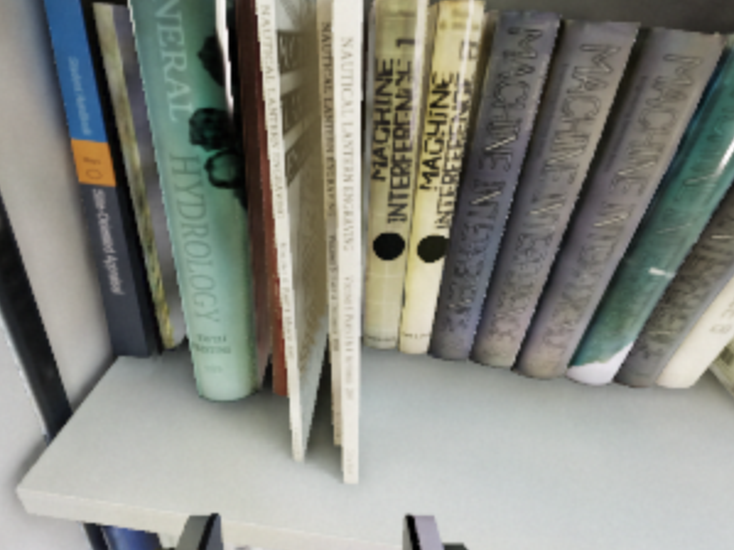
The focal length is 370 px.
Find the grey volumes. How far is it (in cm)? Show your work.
Position in the image: (617, 165)
Edge pixels: (530, 378), (684, 31)
Apparent size = √((684 - 530)² + (378 - 31)²) = 380 px
Real size ≈ 25.1 cm
Distance = focal length × real size / apparent size = 370 × 25.1 / 380 = 24.4 cm
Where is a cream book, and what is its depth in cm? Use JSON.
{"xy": [401, 104], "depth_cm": 21.9}
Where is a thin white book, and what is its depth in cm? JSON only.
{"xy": [349, 52], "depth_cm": 11.0}
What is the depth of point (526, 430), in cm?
25.8
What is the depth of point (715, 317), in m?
0.277
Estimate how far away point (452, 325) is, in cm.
29.1
